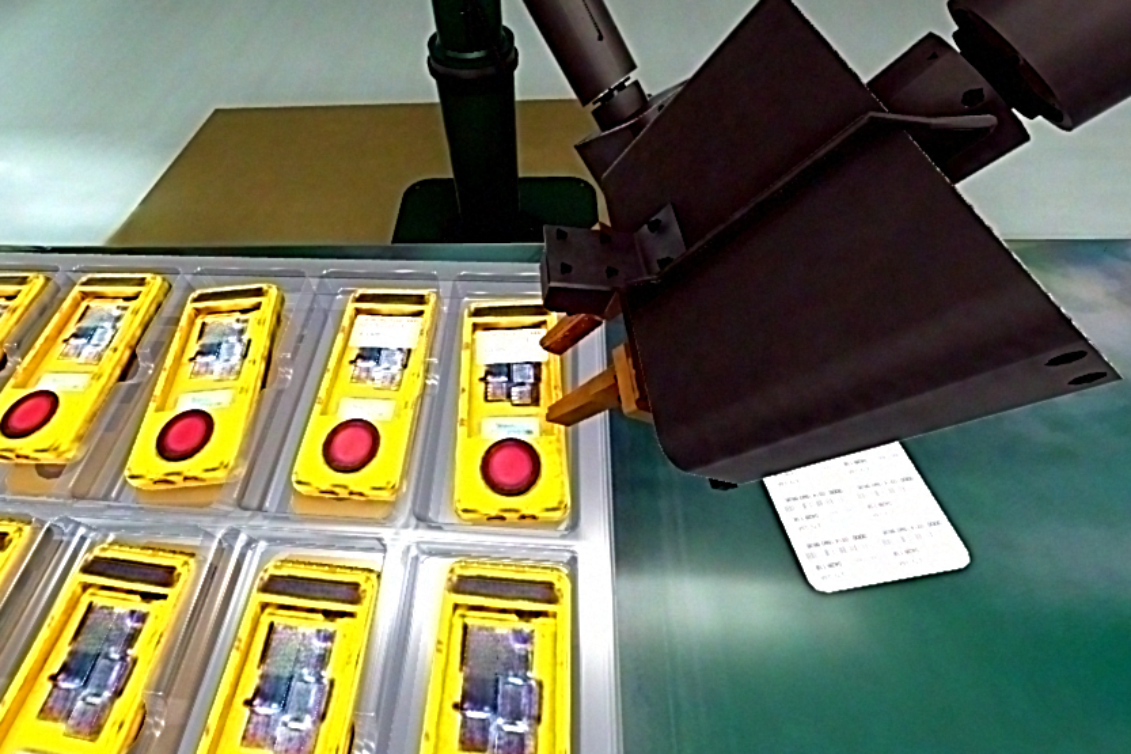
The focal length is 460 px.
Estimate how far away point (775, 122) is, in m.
0.135
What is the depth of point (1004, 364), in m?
0.087
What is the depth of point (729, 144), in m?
0.148
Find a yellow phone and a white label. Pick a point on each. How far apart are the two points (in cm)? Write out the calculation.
Yellow phone: pixel (387, 390), depth ≈ 28.8 cm
White label: pixel (507, 341), depth ≈ 30.1 cm
Difference across the image ≈ 8.0 cm
Depth difference = 30.1 − 28.8 = 1.3 cm
Straight-line distance = √(difference across the image² + depth difference²) = √(8.0² + 1.3²) = 8.1 cm
